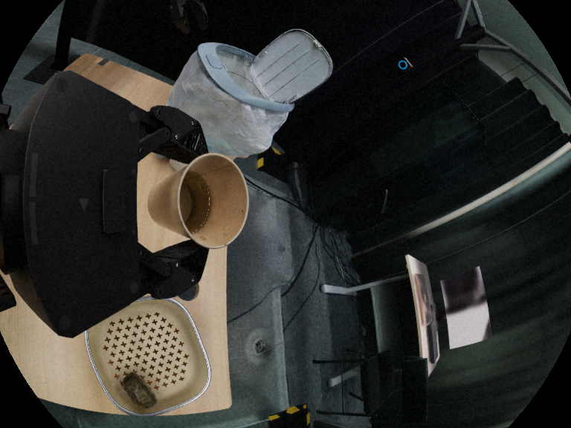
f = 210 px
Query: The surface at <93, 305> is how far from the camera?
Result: 4.4 centimeters
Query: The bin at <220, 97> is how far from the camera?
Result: 27.6 centimeters
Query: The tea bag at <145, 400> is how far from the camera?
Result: 12.4 centimeters
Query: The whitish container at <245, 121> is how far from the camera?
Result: 32.0 centimeters
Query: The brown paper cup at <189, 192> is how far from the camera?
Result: 18.5 centimeters
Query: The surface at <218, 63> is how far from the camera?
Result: 27.0 centimeters
